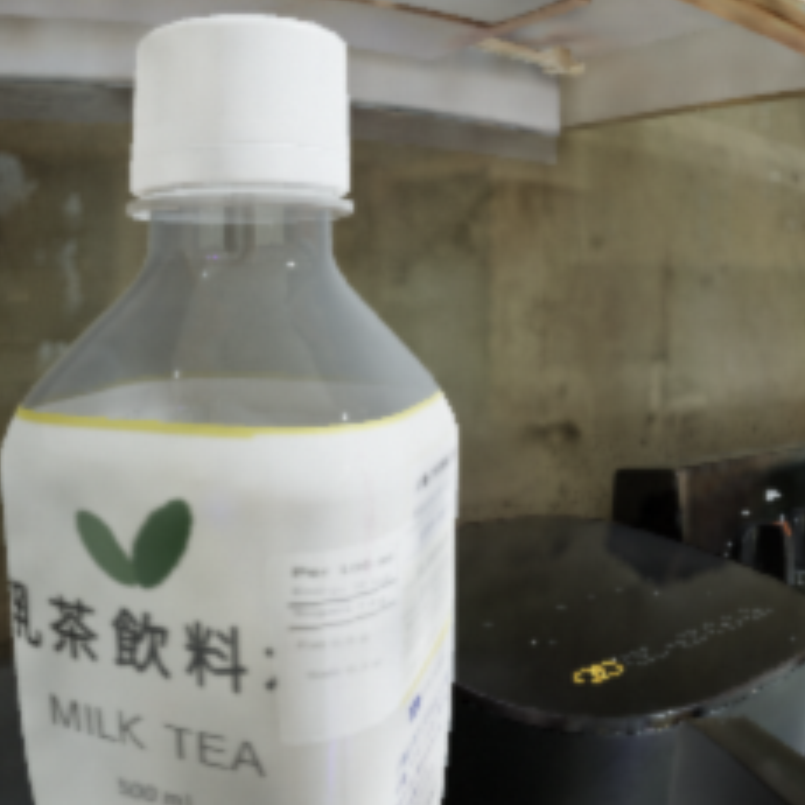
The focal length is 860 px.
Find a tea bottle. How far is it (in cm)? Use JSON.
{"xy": [215, 488], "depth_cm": 9.6}
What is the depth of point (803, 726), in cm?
39.0
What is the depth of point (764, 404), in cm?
78.1
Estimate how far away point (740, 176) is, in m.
0.72
